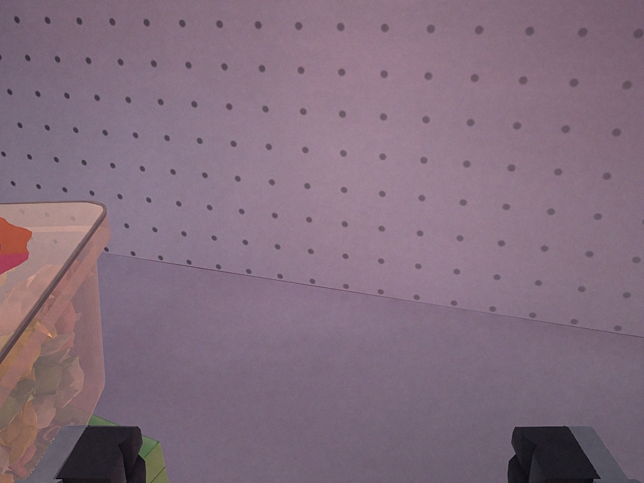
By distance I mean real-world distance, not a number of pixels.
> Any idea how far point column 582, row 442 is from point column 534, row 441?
~9 millimetres
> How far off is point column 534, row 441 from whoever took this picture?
~112 millimetres
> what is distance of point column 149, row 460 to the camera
~162 millimetres
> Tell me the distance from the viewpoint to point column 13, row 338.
~113 millimetres
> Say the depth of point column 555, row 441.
~112 millimetres
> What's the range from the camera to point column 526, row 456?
~113 millimetres
